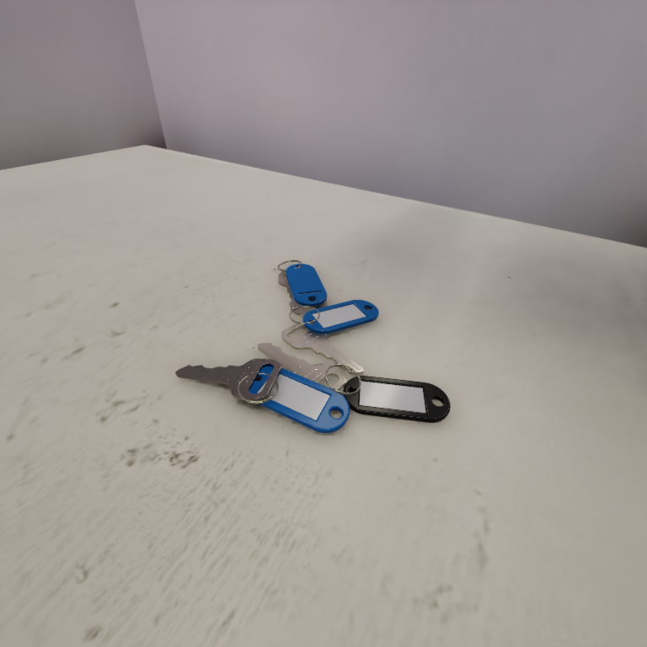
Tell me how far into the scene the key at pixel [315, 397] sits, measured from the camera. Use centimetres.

15.0 cm

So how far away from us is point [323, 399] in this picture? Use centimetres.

14.9 cm

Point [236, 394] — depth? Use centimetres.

14.6 cm

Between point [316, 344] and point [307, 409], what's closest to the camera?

point [307, 409]

